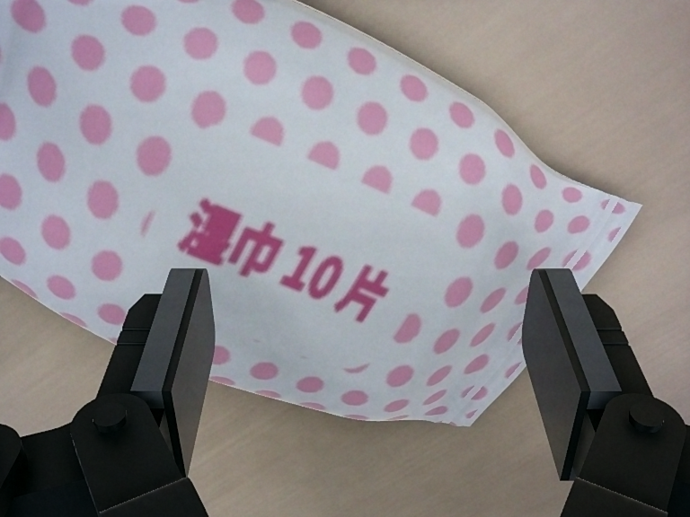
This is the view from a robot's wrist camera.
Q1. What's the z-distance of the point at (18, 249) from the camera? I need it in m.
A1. 0.194

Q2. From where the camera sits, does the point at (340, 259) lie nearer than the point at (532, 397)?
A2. Yep

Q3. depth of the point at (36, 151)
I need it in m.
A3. 0.184

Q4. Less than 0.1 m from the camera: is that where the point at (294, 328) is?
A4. Nope

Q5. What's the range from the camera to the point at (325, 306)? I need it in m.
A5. 0.206

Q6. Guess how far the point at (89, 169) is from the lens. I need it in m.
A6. 0.181

